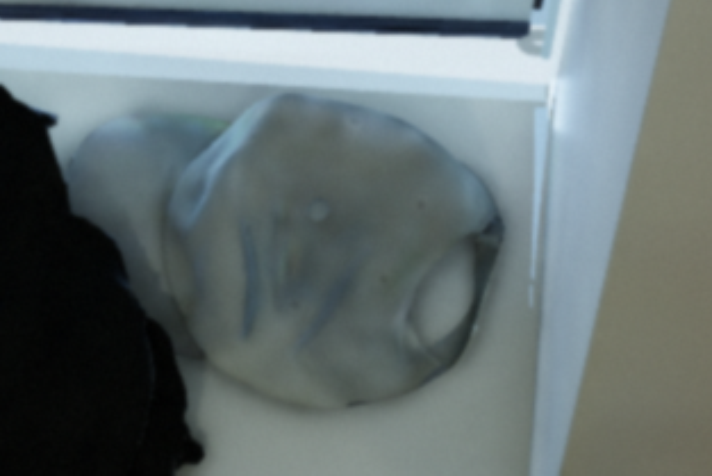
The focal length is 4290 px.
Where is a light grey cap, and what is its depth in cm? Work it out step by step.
Position in the image: (283, 210)
Edges: (229, 375), (322, 98)
Apparent size = √((322 - 229)² + (375 - 98)²) = 292 px
True size ≈ 18.6 cm
Depth = focal length × true size / apparent size = 4290 × 18.6 / 292 = 273.3 cm
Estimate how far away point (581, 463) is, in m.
2.288
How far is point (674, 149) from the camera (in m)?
1.857
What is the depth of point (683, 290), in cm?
202.3
